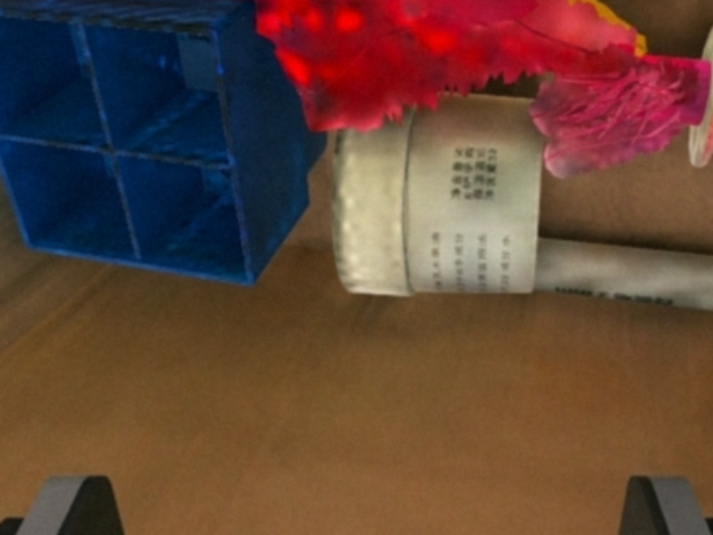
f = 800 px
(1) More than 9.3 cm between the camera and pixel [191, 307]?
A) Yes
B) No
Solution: A)
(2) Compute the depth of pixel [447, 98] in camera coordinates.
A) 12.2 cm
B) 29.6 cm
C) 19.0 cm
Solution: C)
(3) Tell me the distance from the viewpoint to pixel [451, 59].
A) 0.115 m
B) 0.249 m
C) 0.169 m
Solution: C)
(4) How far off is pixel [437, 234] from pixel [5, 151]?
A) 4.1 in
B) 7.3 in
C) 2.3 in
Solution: A)
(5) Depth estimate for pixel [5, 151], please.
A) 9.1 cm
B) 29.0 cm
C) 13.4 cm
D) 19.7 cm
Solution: D)
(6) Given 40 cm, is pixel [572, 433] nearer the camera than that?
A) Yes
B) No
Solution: A)
